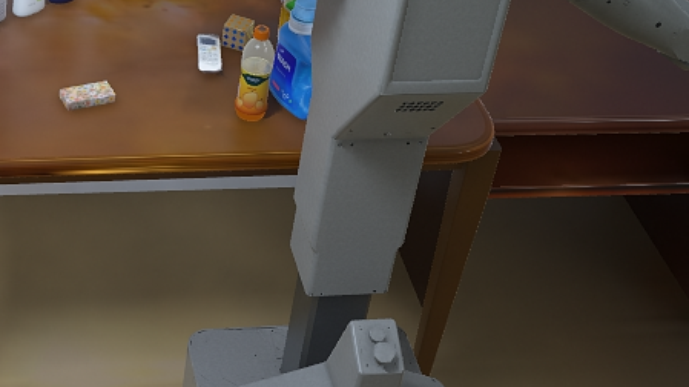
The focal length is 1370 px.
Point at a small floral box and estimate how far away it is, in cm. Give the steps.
Position in the image: (91, 99)
Edge pixels: (61, 100), (113, 90)
Size in pixels = √((113 - 61)² + (100 - 90)²) = 53 px
Real size ≈ 11.2 cm
Depth = focal length × real size / size in pixels = 1370 × 11.2 / 53 = 289.5 cm
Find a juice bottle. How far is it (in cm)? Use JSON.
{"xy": [257, 105], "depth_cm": 281.0}
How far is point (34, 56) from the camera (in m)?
2.971
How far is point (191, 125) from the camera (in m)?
2.809
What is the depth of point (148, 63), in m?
2.981
